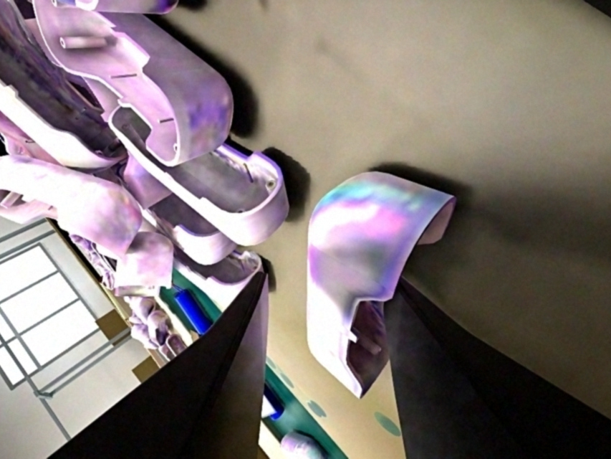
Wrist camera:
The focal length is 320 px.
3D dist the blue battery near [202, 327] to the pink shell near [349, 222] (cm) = 38
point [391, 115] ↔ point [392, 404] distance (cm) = 15
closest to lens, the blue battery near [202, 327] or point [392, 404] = point [392, 404]
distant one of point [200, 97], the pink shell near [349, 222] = point [200, 97]
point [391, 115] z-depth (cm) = 8
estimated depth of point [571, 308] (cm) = 7
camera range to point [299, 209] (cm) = 13
